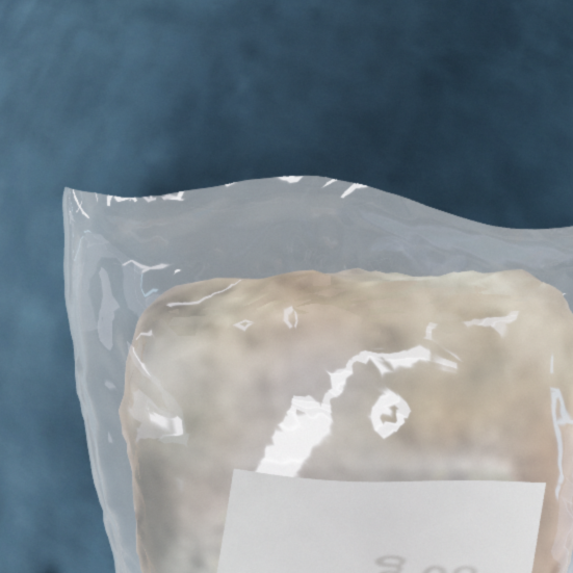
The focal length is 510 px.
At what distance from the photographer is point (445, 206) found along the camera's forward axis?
104 millimetres

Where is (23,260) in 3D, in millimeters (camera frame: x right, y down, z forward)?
(-64, -7, 112)

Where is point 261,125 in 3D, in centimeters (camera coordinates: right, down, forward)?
(-0.6, -3.6, 10.8)

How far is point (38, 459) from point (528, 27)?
162 millimetres

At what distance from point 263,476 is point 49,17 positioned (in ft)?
0.420

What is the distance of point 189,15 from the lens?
0.111m

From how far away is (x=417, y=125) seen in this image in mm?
105

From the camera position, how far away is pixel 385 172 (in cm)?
10.6

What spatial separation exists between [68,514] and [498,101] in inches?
5.67

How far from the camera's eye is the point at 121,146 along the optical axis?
11.1cm

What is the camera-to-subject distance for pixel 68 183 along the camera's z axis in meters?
0.112

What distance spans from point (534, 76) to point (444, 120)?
0.027 meters

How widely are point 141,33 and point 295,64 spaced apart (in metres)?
0.040

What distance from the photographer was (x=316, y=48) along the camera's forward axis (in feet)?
0.354

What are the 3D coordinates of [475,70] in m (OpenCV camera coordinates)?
(0.043, -0.051, 0.105)

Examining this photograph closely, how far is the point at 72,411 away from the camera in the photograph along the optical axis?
110mm

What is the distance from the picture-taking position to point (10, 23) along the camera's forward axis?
4.54 inches
